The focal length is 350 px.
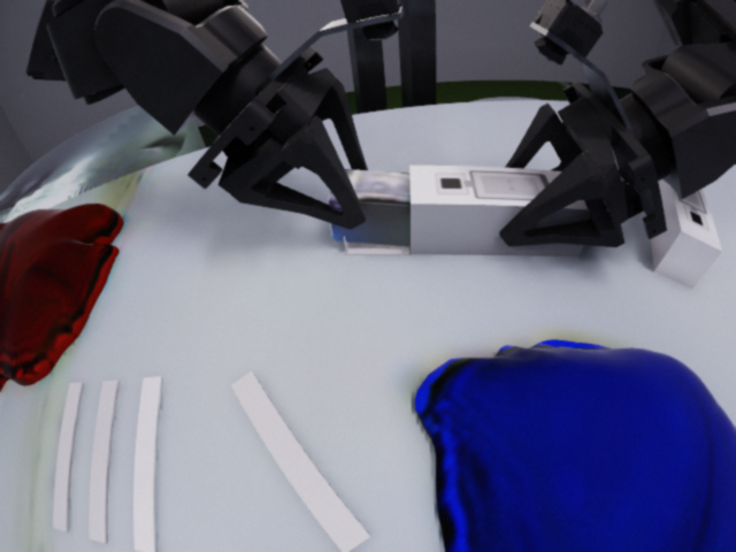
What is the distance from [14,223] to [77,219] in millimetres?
121

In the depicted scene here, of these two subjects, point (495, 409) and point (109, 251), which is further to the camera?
point (109, 251)

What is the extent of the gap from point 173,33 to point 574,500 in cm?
25.0

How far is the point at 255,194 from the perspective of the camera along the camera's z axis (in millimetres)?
187

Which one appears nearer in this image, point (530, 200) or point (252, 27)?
point (252, 27)

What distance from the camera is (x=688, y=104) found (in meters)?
0.113

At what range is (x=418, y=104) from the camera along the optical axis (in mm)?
580

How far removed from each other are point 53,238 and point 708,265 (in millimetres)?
530

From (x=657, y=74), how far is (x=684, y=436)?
0.191m

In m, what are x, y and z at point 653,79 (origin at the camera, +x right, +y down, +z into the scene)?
(0.164, -0.113, 0.129)

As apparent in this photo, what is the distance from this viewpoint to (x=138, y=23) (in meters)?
0.106

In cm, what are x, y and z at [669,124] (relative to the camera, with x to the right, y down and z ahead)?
(15.7, -7.9, 12.0)

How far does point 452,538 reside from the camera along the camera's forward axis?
0.121m

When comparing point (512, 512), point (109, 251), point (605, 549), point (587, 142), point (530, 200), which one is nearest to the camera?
point (605, 549)

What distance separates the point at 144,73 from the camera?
12.7 cm

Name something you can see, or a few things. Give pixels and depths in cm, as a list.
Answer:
- white strip (297,469): 15.2 cm
- bottle (374,198): 21.0 cm

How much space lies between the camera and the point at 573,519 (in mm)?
88

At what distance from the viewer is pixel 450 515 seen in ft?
0.417
